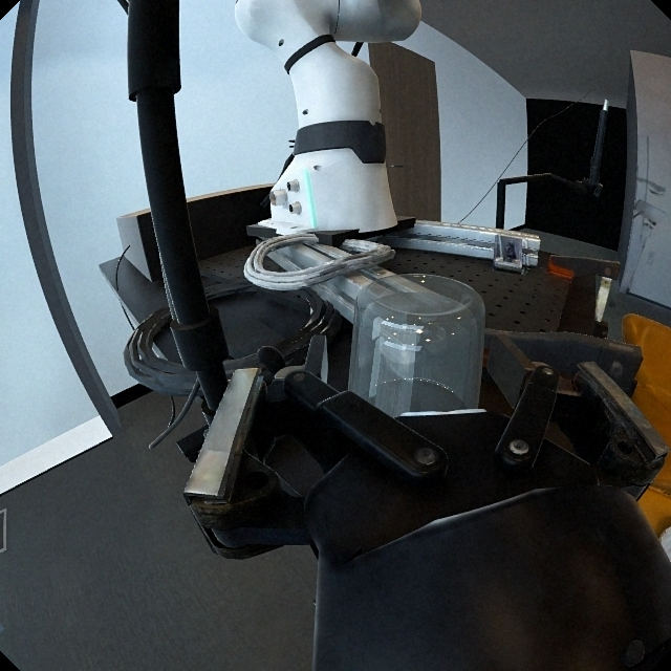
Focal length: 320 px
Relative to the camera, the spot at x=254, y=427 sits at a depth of eleven centimetres.
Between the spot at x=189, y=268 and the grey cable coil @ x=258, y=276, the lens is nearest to the spot at x=189, y=268.
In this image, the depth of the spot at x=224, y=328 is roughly thirty centimetres.
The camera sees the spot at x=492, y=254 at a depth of forty centimetres.
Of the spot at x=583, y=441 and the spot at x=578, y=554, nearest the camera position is the spot at x=578, y=554.
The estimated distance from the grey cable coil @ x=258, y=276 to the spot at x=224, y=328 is seven centimetres.
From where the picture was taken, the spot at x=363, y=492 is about seven centimetres away.
